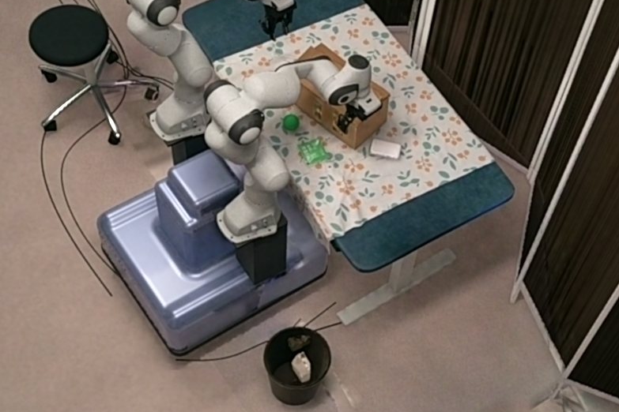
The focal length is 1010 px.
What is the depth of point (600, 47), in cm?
351.9
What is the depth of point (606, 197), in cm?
333.9
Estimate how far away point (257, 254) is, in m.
3.656
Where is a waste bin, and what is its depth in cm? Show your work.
Location: (292, 353)
Edge pixels: (264, 349), (323, 379)
Apparent size = √((323 − 264)² + (379 − 349)²) = 66 px
True size ≈ 25.3 cm
Distance from the camera = focal length × true size ÷ apparent size = 1010 × 25.3 ÷ 66 = 387.2 cm
